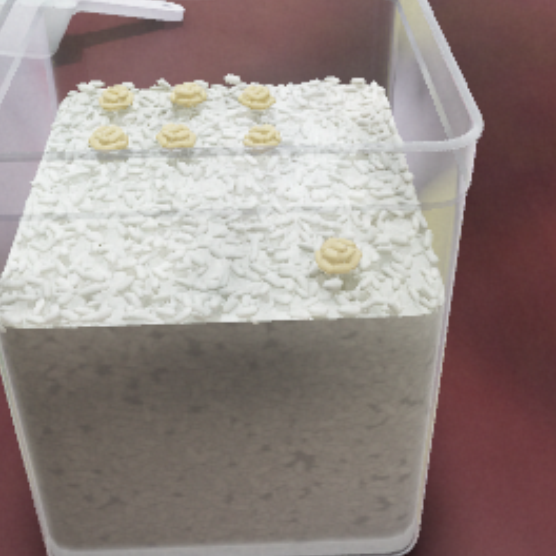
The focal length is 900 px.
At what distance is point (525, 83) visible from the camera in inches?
17.61

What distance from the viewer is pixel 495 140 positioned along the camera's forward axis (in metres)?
0.40

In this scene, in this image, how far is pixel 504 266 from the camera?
0.33m

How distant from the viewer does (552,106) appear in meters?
0.43

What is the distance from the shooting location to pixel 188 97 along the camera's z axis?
0.803 feet

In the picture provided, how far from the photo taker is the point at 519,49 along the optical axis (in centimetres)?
47.9

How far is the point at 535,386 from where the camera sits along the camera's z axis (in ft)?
0.94

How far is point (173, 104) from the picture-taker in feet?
0.83

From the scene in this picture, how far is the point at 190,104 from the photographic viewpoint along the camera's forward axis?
0.24m
